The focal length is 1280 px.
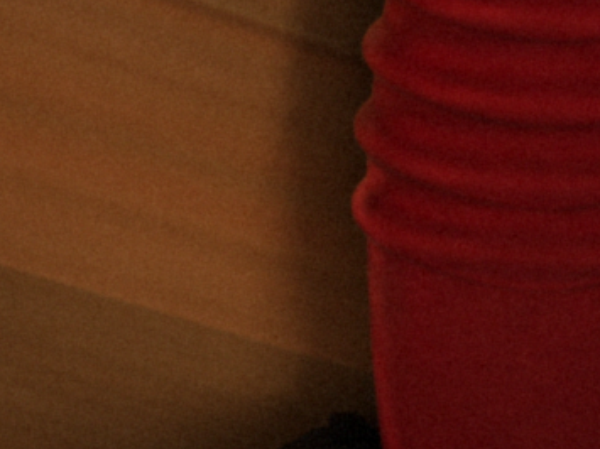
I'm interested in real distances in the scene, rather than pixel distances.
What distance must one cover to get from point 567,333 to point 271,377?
0.04 metres

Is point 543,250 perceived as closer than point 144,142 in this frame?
Yes

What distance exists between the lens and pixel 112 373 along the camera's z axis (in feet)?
0.39

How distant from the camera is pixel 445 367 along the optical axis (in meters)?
0.09

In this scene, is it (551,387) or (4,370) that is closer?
(551,387)

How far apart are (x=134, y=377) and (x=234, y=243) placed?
1.8 centimetres

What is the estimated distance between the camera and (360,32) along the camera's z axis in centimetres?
9.9

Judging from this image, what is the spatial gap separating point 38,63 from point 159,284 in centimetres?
2.3

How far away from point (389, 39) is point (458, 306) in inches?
0.72

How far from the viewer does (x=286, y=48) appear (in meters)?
0.10

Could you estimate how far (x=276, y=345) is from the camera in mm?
116

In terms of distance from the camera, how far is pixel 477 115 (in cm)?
7.9

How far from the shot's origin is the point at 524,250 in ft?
0.27

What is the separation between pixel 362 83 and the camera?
10.1cm

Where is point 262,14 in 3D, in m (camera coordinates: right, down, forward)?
(-0.003, -0.016, 0.098)

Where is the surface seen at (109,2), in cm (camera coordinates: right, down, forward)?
(-1.5, -1.7, 9.9)

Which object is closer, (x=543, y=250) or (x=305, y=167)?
(x=543, y=250)
